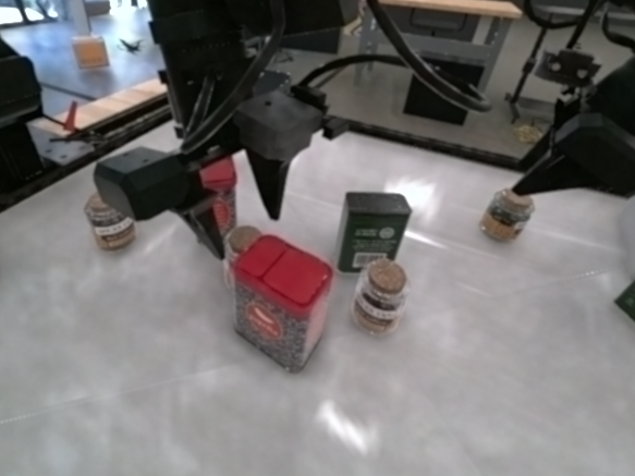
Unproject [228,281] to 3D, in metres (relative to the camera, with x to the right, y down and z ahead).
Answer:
(-0.086, 0.035, 0.311)

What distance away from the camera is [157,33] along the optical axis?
17.2 cm

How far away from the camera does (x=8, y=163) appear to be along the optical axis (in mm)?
340

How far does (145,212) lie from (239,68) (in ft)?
0.35

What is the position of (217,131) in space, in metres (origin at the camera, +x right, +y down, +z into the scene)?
(-0.068, -0.071, 0.200)

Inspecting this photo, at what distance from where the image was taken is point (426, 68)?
141mm

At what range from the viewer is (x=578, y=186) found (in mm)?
307

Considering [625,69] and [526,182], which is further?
[526,182]

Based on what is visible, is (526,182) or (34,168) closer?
(526,182)

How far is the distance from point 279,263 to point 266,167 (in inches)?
3.45

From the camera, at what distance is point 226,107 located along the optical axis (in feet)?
0.42

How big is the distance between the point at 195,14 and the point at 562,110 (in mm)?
368

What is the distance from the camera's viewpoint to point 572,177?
0.31 metres

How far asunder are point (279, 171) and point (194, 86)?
0.10 metres

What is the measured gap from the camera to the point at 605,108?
0.924 ft

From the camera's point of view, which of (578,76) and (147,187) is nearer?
(147,187)

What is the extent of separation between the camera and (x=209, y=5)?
165mm
